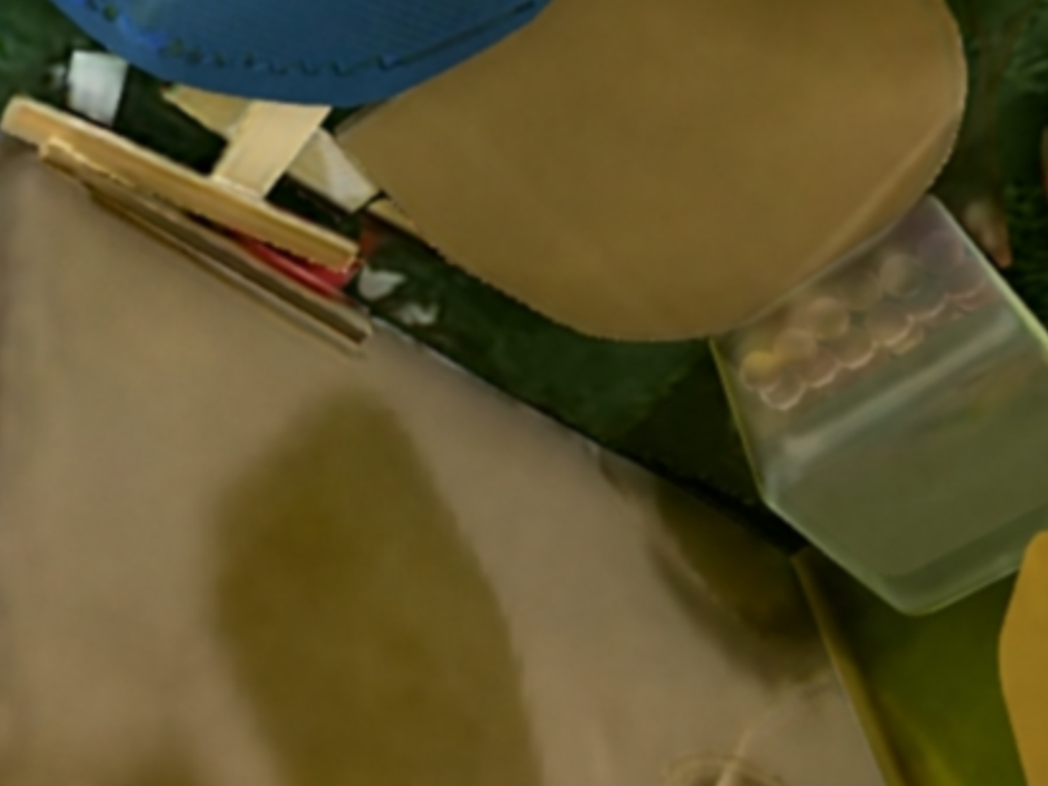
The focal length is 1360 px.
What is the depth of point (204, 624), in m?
0.151
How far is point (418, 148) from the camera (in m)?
0.188
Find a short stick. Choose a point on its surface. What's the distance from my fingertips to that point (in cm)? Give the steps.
Where the fingertips would meet: pixel (377, 581), depth ≈ 9.8 cm
Short stick: pixel (136, 169), depth ≈ 18.2 cm
Forward = object depth - fingertip depth = 18.2 - 9.8 = 8.4 cm
Right of the fingertips ≈ -3.1 cm
Down from the fingertips ≈ -3.7 cm
Straight-line distance = √(forward² + right² + down²) = √(8.4² + (-3.1)² + (-3.7)²) = 9.7 cm
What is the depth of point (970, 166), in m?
0.207
